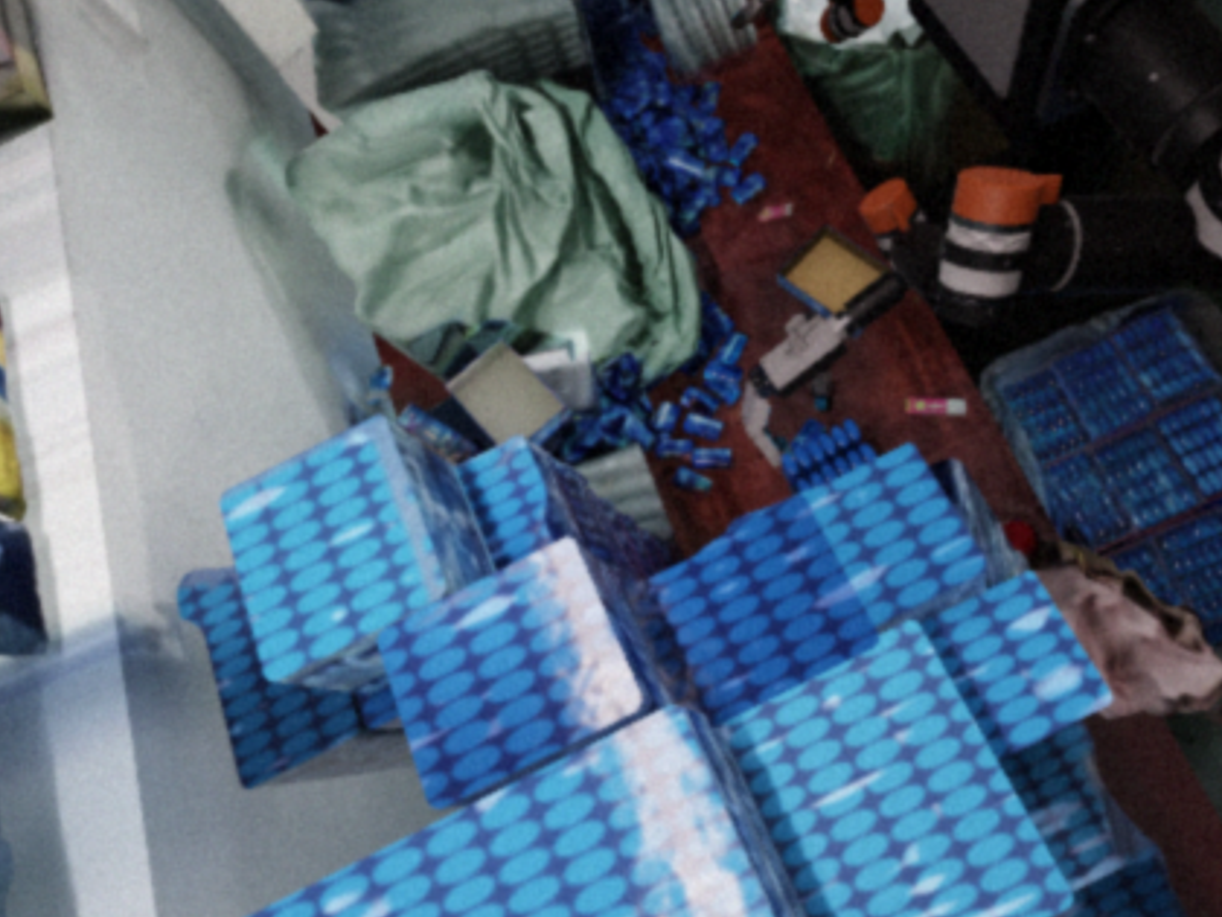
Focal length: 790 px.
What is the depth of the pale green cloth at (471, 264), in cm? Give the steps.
Real span ≈ 48.8 cm
Edge pixels: (363, 323), (642, 173)
Span in pixels = √((642 - 363)² + (323 - 173)²) = 317 px
Distance from the camera = focal length · real span / span in pixels = 790 · 48.8 / 317 = 121.6 cm
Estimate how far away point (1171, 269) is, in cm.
88.1
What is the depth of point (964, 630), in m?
0.671
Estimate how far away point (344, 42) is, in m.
1.344
